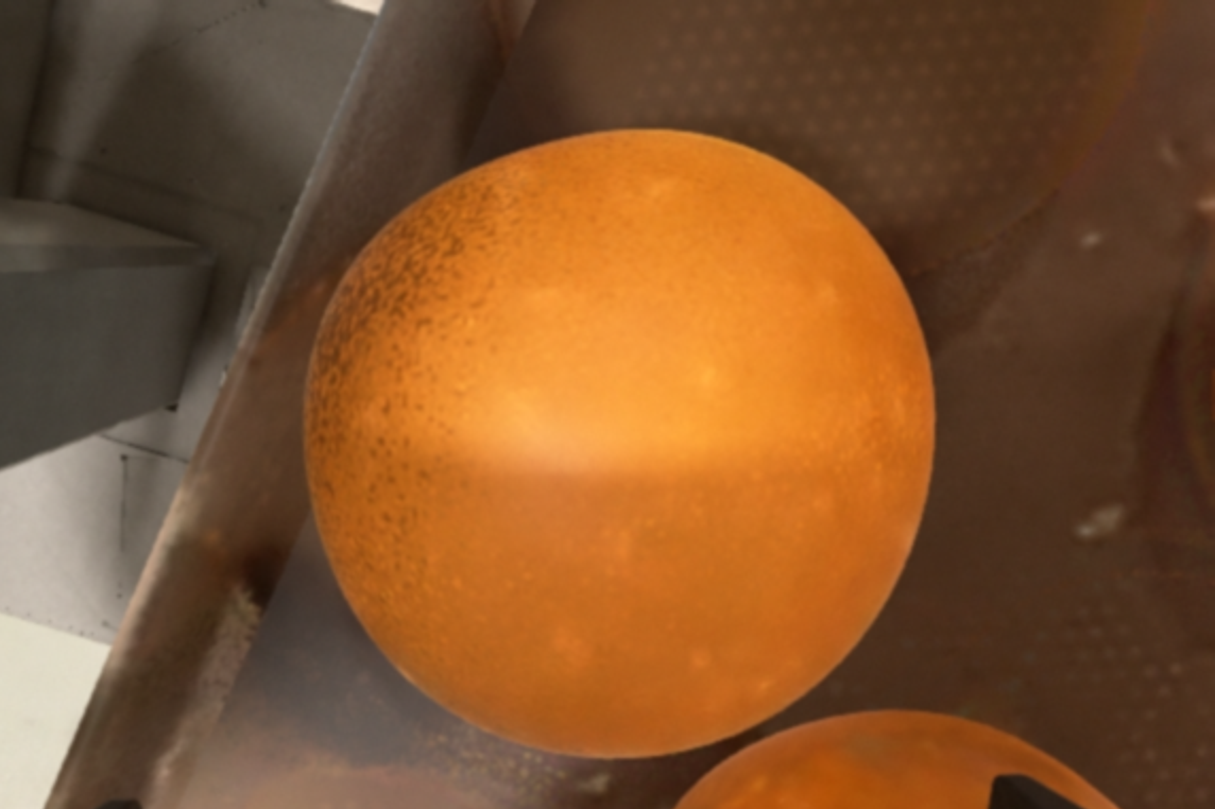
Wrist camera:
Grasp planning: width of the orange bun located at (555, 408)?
Approximately 89 millimetres.
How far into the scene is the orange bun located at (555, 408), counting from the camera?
Looks like 137 millimetres.
